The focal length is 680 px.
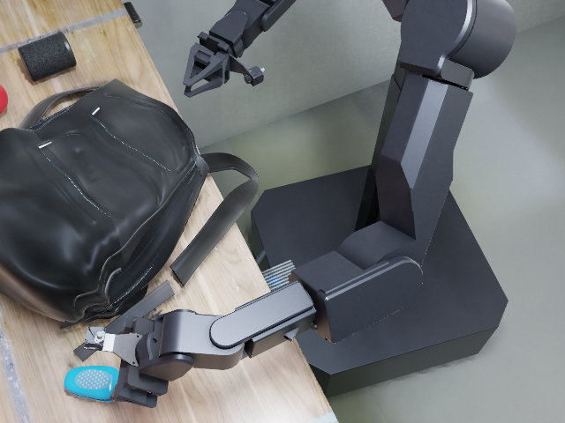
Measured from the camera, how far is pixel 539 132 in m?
2.563

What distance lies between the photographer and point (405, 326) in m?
1.860

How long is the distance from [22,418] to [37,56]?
74.1cm

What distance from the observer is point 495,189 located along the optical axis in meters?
2.419

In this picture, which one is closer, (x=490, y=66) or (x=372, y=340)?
(x=490, y=66)

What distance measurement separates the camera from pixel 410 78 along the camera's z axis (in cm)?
96.2

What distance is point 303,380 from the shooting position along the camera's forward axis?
1.142 m

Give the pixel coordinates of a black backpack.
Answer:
(66, 250)

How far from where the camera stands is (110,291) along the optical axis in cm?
115.1

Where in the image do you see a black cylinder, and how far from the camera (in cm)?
(40,60), 142.6 cm

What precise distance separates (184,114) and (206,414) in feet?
4.532

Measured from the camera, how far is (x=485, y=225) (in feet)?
7.678

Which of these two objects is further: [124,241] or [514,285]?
[514,285]

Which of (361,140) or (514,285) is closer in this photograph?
(514,285)

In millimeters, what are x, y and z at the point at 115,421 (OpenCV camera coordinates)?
(-269, 339, 1097)

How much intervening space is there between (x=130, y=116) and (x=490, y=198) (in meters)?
1.526

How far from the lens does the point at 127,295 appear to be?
116.7 centimetres

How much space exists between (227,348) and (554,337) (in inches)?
60.86

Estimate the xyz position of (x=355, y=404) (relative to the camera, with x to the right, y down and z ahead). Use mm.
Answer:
(212, 564, 1998)
